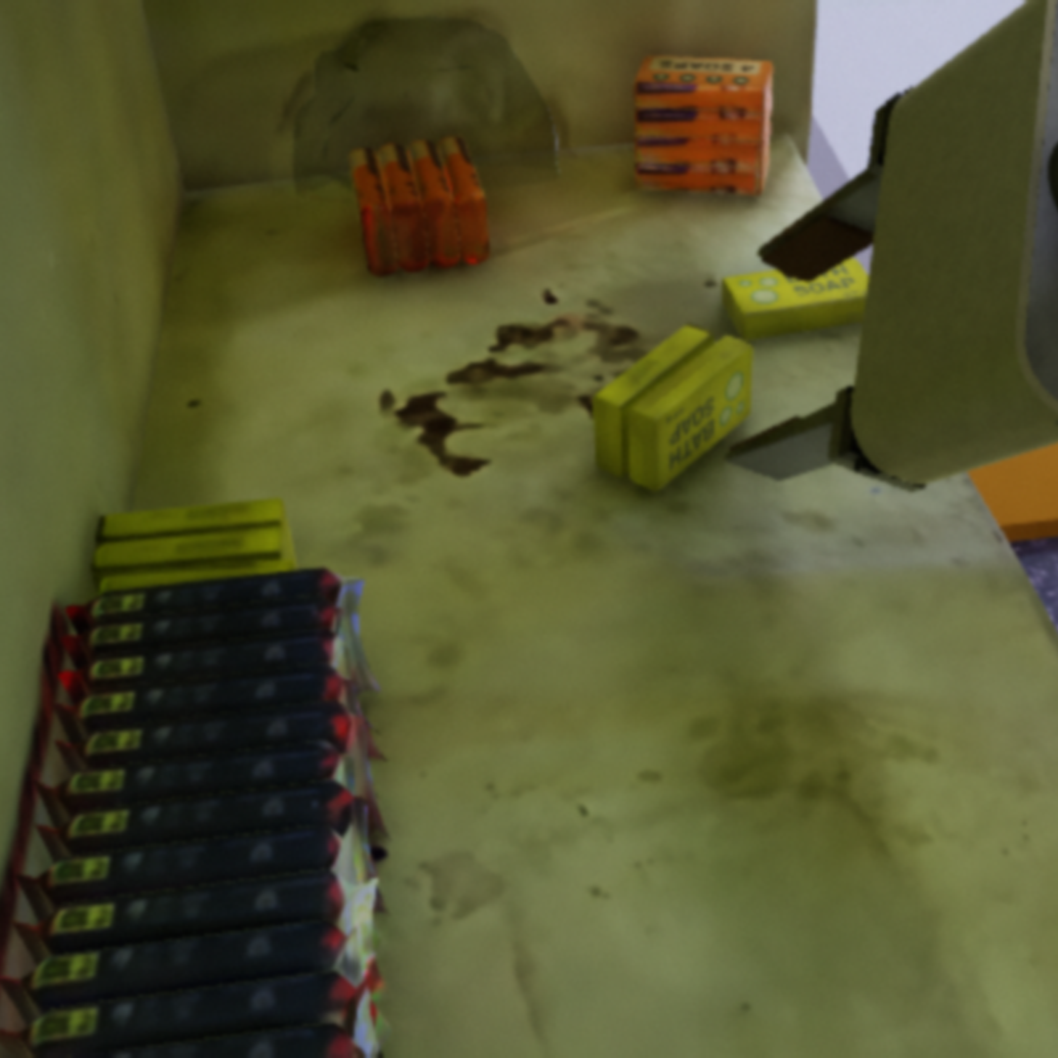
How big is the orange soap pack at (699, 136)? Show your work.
Real size ≈ 7.0 cm
Edge pixels: (697, 192), (704, 58)
Size in pixels = √((704 - 697)² + (192 - 58)²) = 134 px
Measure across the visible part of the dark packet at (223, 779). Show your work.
Real size ≈ 9.1 cm
Edge pixels: (42, 799), (354, 765)
Size in pixels = √((354 - 42)² + (799 - 765)²) = 314 px
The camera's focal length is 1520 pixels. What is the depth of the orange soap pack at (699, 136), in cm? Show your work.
Distance = focal length · real size / size in pixels = 1520 · 7.0 / 134 = 79.4 cm
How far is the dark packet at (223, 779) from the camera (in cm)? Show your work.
Distance = focal length · real size / size in pixels = 1520 · 9.1 / 314 = 44.1 cm
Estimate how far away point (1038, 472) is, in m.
2.130
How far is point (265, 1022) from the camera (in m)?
0.380
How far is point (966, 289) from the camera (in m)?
0.462
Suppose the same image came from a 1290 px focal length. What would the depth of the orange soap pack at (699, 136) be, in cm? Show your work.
Distance = focal length · real size / size in pixels = 1290 · 7.0 / 134 = 67.4 cm
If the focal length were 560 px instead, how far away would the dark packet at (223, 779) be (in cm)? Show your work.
Distance = focal length · real size / size in pixels = 560 · 9.1 / 314 = 16.2 cm
